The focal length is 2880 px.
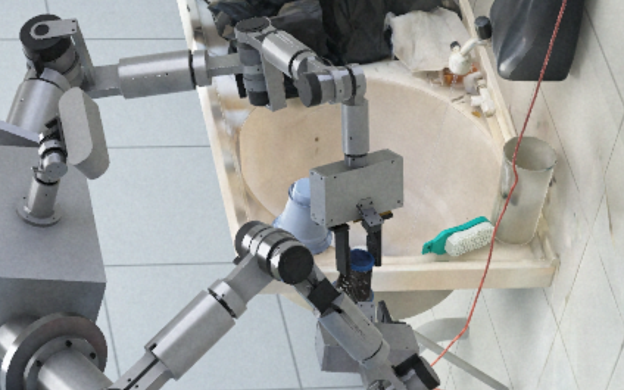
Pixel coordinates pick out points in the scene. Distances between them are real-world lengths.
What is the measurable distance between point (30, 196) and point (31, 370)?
0.269m

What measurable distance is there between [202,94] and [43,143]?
2.902ft

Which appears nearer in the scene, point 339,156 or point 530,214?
point 530,214

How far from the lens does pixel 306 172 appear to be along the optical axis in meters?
5.138

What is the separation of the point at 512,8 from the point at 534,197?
12.44 inches

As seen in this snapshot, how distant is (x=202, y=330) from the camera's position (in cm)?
393.7

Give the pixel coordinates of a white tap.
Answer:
[461,56]

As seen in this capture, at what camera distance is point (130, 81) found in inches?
179.05

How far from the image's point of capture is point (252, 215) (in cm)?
475.5

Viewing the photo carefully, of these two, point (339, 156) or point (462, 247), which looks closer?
point (462, 247)

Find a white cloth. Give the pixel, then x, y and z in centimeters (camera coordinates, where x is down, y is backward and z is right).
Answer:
[427, 52], at (-25.2, -507.4, 20.4)

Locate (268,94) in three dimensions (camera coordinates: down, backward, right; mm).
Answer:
(-158, -4535, -68)

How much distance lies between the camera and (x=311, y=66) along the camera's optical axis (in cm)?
434.0

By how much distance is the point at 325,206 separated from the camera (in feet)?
14.209

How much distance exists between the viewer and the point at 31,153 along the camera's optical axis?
4.305 meters

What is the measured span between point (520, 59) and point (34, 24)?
2.553 feet

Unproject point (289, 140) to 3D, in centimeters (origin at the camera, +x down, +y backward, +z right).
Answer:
(-9.6, -508.1, -4.0)

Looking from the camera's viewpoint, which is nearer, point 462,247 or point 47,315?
point 47,315

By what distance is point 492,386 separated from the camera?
4.969 metres
